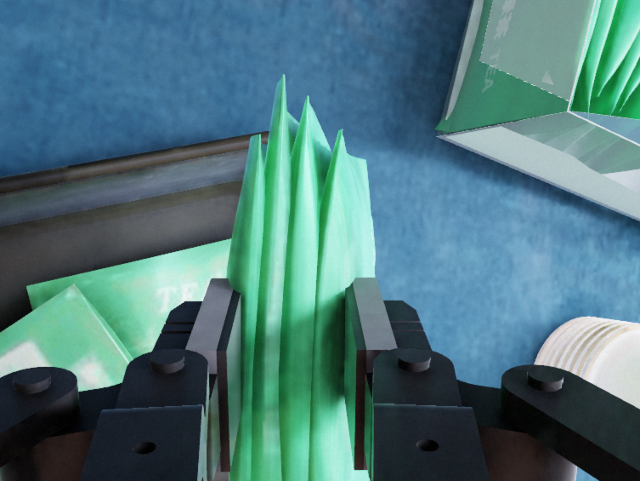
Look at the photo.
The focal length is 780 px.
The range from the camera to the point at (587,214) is 41.8 cm.
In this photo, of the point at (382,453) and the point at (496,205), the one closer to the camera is the point at (382,453).
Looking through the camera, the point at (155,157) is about 28.5 cm away.
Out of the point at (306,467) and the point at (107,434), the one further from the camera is the point at (306,467).
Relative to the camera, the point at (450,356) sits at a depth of 38.3 cm.
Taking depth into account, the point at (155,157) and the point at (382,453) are 21.8 cm apart.
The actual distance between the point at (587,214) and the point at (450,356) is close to 11.2 cm.
